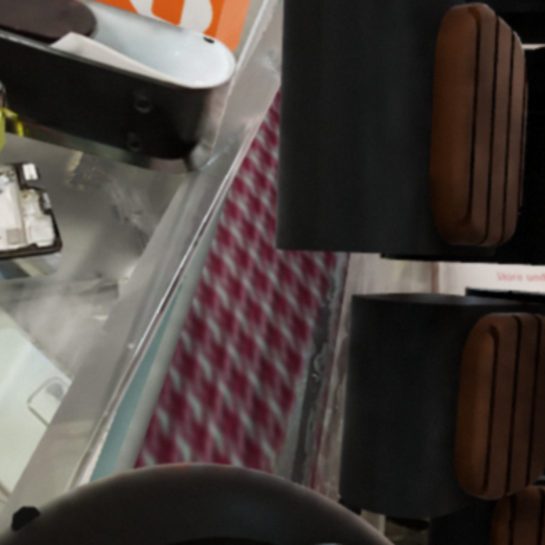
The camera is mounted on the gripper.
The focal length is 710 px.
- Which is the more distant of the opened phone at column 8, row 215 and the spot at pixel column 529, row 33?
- The opened phone at column 8, row 215
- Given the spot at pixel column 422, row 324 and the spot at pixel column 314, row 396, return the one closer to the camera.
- The spot at pixel column 422, row 324
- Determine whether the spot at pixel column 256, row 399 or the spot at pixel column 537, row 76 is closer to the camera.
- The spot at pixel column 537, row 76
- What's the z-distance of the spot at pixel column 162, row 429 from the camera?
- ~162.8 centimeters
